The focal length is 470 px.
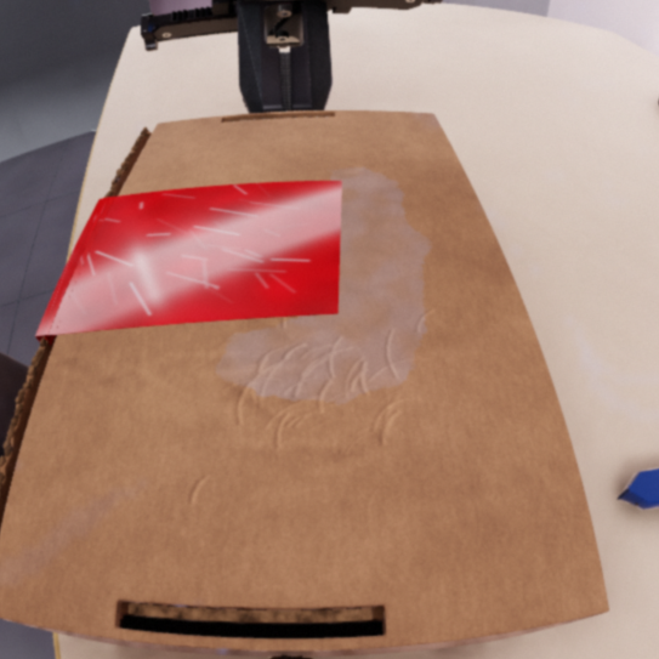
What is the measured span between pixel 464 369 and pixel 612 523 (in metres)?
0.085

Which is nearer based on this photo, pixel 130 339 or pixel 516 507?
pixel 516 507

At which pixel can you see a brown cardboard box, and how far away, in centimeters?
[242, 279], 9.3 centimeters

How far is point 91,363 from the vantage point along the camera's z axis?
0.080 metres

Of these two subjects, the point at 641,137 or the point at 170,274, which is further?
the point at 641,137

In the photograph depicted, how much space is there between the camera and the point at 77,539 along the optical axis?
58 millimetres

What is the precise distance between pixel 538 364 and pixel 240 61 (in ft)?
0.488

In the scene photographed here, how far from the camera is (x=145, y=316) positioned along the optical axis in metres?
0.087

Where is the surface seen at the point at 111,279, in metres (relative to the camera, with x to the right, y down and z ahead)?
(-0.047, -0.011, 0.094)

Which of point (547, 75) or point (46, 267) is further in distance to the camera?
point (46, 267)

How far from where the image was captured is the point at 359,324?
0.281ft

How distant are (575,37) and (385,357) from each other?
723 mm

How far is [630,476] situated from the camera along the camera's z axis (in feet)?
0.405

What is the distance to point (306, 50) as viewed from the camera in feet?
0.504

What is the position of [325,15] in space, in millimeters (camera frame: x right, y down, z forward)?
(0, -124, 158)

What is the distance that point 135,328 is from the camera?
8.5cm

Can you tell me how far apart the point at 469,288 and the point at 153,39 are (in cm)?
17.9

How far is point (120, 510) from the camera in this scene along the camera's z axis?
0.203ft
